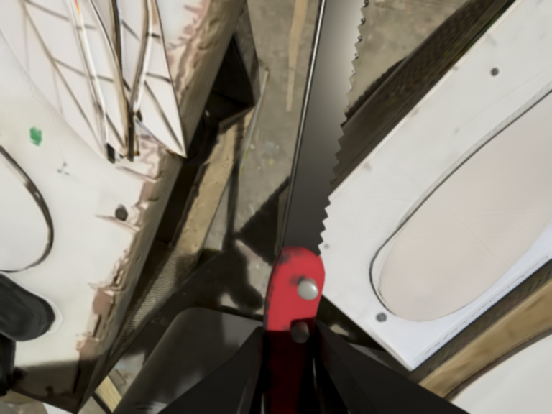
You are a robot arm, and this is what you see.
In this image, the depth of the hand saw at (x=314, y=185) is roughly 3.8 inches.
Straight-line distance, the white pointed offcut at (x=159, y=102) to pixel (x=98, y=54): 1.4 inches.
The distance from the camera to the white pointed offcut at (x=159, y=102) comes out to 6.5 inches.
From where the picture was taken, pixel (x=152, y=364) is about 13.6 inches away.
